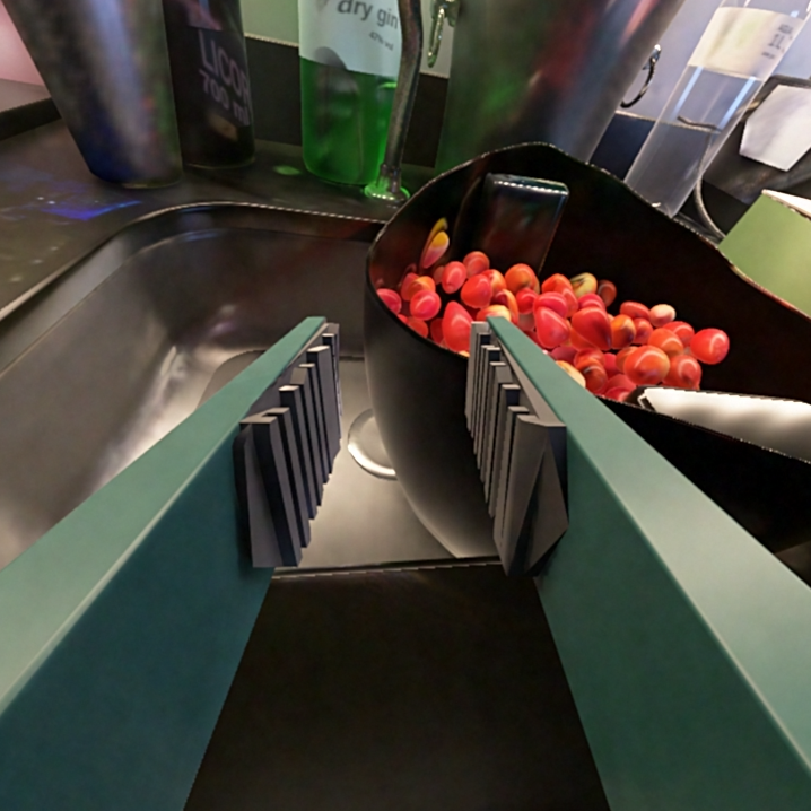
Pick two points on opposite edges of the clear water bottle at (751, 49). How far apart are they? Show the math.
Physical size: about 8.4 cm
Edge pixels: (710, 22), (775, 65)
Size in pixels = sqrt((775 - 710)^2 + (65 - 22)^2) = 78 px
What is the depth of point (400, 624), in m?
0.114
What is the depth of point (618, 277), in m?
0.318
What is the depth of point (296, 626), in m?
0.109
